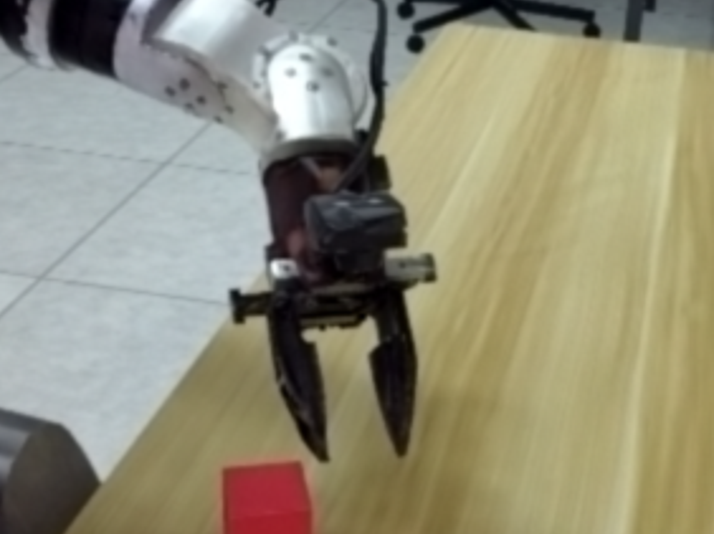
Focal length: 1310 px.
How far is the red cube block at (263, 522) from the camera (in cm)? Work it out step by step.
Actual size ≈ 4.1 cm
Edges: (223, 526), (313, 518)
Size in pixels = √((313 − 223)² + (526 − 518)²) = 90 px
Depth = focal length × actual size / size in pixels = 1310 × 4.1 / 90 = 59.7 cm
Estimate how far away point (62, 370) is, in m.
2.126
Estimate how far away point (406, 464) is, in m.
0.700
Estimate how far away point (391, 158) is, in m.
1.095
